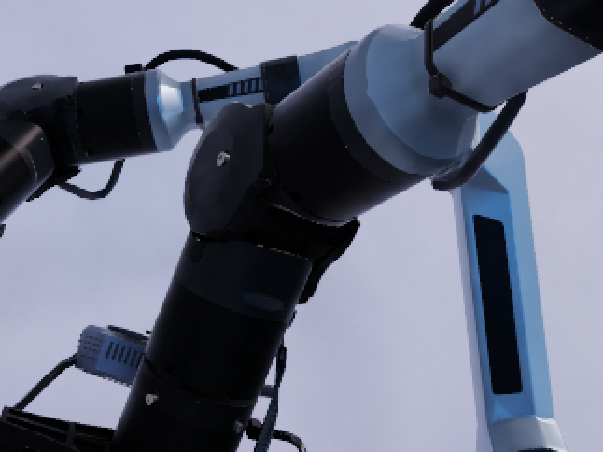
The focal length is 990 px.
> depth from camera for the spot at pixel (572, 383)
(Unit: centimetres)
Approximately 95.0 centimeters
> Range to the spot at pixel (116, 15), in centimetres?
Approximately 96.3 centimeters
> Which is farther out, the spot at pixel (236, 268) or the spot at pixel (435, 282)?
The spot at pixel (435, 282)
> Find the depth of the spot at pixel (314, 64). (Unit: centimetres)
Approximately 67.3 centimeters
